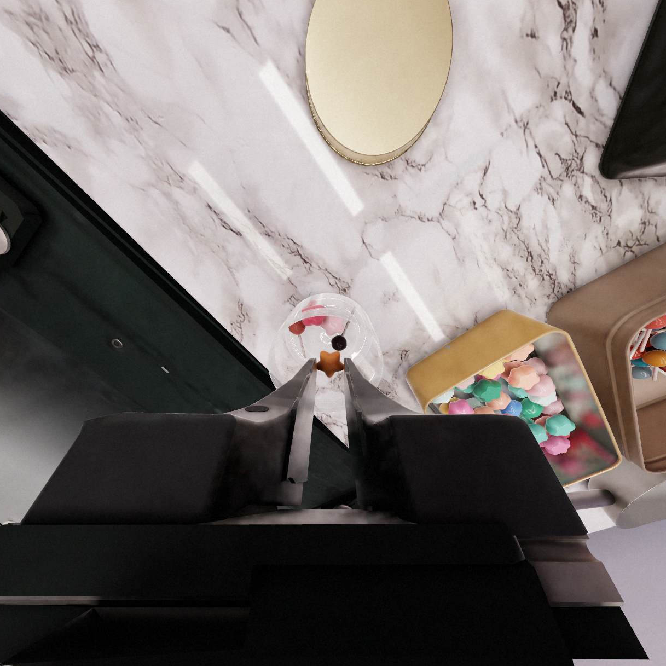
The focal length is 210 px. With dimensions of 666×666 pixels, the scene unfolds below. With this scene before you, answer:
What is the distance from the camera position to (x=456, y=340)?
7.53 inches

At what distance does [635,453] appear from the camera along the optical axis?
173mm

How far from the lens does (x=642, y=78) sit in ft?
0.41

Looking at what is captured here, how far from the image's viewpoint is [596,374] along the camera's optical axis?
6.48 inches

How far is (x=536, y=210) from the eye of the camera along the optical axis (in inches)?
6.13

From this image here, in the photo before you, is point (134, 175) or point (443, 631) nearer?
point (443, 631)

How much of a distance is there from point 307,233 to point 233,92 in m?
0.09

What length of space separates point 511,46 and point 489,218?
90mm

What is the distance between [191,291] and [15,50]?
15.9 cm

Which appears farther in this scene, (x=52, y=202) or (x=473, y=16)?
(x=52, y=202)

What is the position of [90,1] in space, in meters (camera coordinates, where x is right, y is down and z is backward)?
(-0.136, -0.186, -0.126)

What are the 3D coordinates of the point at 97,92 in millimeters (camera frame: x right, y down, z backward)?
(-149, -152, -140)

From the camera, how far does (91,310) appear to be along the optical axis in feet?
0.63

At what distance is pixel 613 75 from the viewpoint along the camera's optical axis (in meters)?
0.13

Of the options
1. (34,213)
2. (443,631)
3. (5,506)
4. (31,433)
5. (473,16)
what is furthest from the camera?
(5,506)

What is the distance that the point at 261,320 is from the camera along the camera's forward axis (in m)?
0.20

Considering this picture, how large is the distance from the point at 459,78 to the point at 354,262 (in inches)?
4.89

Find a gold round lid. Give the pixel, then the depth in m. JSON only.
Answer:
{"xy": [382, 53], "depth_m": 0.118}

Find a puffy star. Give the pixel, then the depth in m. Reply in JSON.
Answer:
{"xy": [530, 378], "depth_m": 0.177}
